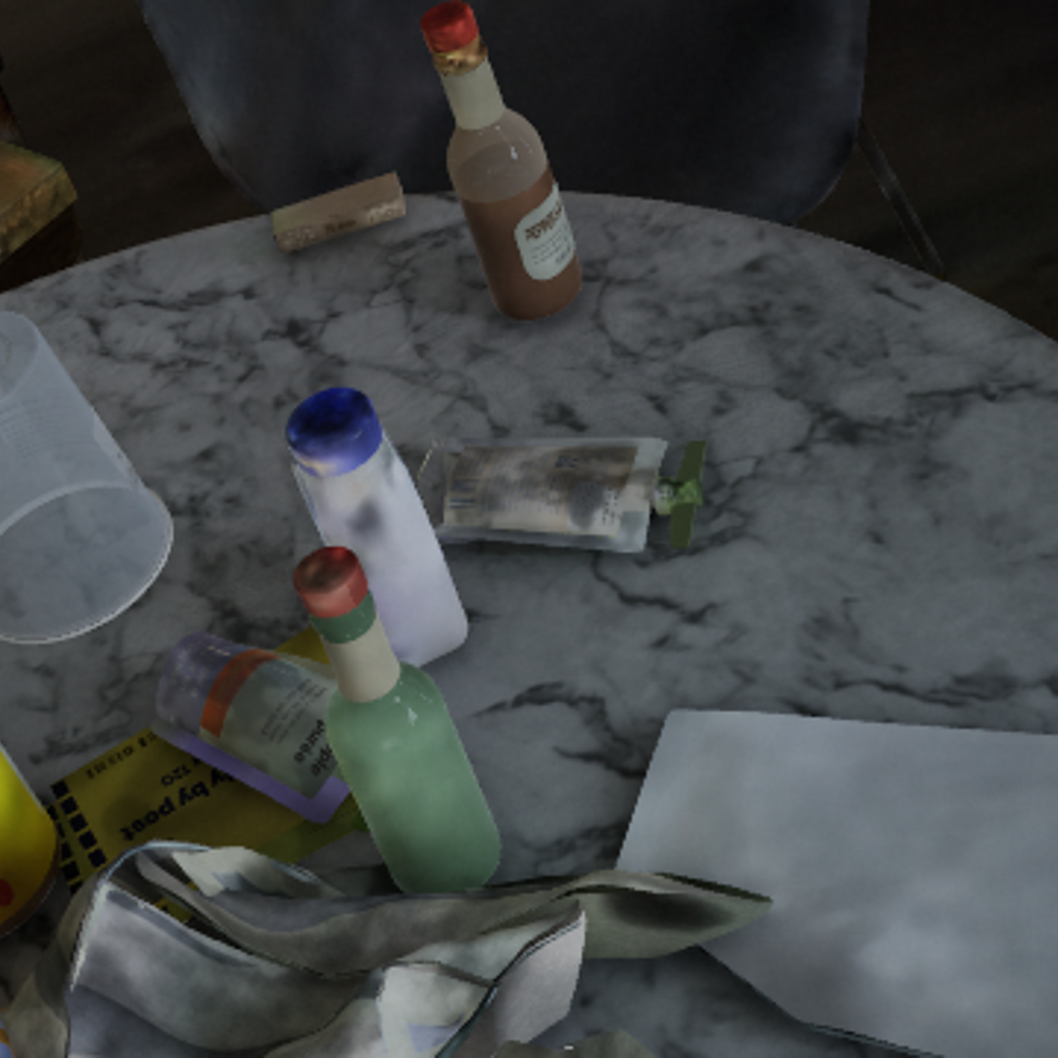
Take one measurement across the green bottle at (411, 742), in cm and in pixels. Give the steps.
True size ≈ 4.7 cm
Opposite edges: (343, 773), (452, 725)
Size in the image = √((452 - 343)² + (773 - 725)²) = 119 px
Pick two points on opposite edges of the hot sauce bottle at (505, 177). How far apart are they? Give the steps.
True size ≈ 4.9 cm
Opposite edges: (456, 195), (549, 163)
Size in the image = √((549 - 456)² + (195 - 163)²) = 98 px
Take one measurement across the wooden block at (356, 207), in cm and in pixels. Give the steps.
True size ≈ 7.8 cm
Opposite edges: (273, 235), (402, 192)
Size in the image = √((402 - 273)² + (235 - 192)²) = 136 px
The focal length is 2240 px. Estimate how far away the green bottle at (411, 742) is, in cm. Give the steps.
Depth = focal length · true size / size in the image = 2240 · 4.7 / 119 = 88.5 cm
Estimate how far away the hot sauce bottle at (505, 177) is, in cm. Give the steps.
Depth = focal length · true size / size in the image = 2240 · 4.9 / 98 = 112.0 cm
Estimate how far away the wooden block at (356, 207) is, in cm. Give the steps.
Depth = focal length · true size / size in the image = 2240 · 7.8 / 136 = 128.5 cm
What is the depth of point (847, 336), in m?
1.082
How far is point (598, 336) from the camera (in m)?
1.148
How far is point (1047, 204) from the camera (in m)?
2.214
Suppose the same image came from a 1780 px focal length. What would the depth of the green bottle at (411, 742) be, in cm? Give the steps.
Depth = focal length · true size / size in the image = 1780 · 4.7 / 119 = 70.3 cm
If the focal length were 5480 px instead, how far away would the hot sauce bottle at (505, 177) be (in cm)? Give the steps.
Depth = focal length · true size / size in the image = 5480 · 4.9 / 98 = 274.0 cm
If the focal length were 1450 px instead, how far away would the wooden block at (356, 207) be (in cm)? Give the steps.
Depth = focal length · true size / size in the image = 1450 · 7.8 / 136 = 83.2 cm
